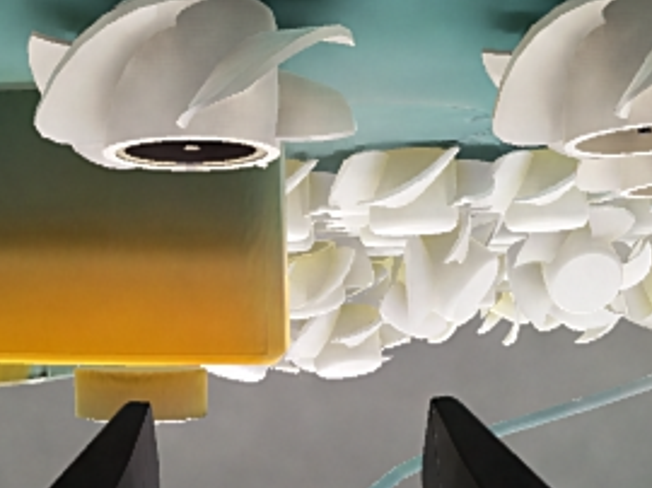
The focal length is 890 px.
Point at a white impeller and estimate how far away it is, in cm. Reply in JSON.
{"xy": [143, 73], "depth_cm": 11.4}
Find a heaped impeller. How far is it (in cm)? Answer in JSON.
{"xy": [583, 279], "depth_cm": 25.6}
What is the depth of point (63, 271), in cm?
16.0
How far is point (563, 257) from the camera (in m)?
0.26
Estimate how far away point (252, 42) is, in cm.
11.2
